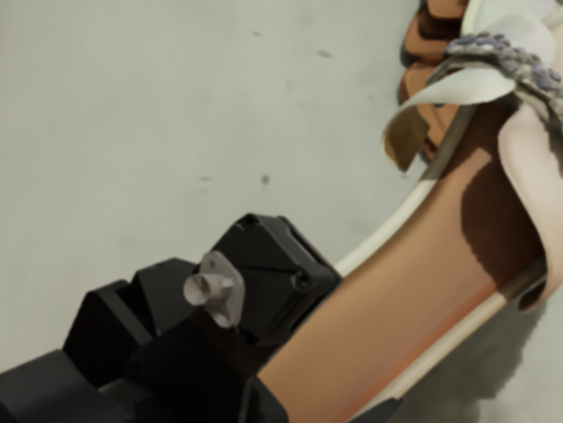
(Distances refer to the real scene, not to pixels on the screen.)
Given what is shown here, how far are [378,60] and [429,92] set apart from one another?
22.1cm

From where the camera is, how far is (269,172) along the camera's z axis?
54.8cm

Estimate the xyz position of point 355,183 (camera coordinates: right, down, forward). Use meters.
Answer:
(0.041, -0.016, 0.543)

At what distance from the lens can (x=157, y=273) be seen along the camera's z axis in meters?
0.31

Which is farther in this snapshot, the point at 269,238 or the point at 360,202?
the point at 360,202

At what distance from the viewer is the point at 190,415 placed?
0.908 feet

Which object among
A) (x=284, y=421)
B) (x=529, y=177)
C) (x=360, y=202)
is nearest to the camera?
(x=284, y=421)

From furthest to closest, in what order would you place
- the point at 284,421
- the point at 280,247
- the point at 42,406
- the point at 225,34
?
the point at 225,34, the point at 284,421, the point at 42,406, the point at 280,247

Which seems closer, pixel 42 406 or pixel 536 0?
pixel 42 406

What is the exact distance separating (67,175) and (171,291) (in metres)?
0.26

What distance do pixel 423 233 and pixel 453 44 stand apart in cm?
7.8

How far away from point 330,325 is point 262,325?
0.13m

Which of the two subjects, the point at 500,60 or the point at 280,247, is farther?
the point at 500,60

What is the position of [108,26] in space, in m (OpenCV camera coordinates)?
(-0.112, -0.119, 0.611)

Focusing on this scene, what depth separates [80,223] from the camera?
53.6 cm

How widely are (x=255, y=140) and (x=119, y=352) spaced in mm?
278

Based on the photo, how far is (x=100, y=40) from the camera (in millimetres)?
606

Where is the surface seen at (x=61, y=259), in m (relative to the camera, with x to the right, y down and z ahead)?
(-0.123, 0.027, 0.524)

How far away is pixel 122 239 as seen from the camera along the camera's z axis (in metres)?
0.53

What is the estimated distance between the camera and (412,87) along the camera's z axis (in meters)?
0.57

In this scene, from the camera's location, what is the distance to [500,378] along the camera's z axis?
480 mm

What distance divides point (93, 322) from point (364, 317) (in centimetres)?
11.1

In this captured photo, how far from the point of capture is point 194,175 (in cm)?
55.0
